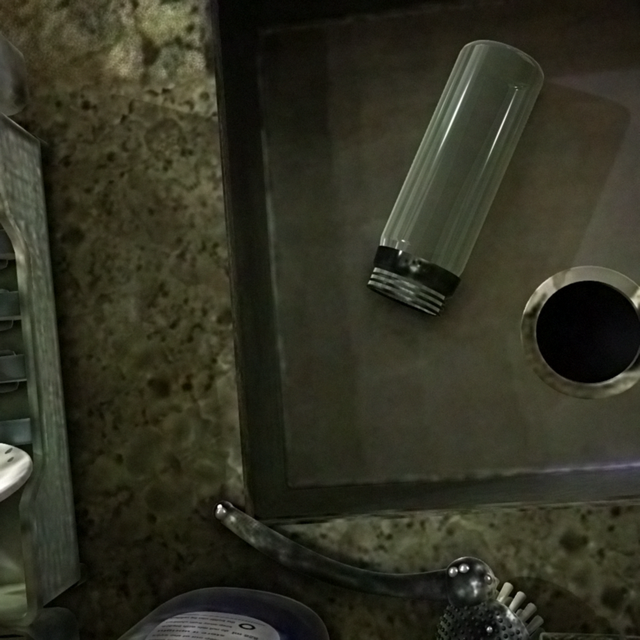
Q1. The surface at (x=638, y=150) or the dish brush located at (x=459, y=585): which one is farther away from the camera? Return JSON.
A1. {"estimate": "surface at (x=638, y=150)"}

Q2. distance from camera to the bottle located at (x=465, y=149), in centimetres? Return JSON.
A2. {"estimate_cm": 59.2}

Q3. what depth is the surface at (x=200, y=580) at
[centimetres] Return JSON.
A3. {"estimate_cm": 50.6}

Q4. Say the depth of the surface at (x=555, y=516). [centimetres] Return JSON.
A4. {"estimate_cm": 48.1}

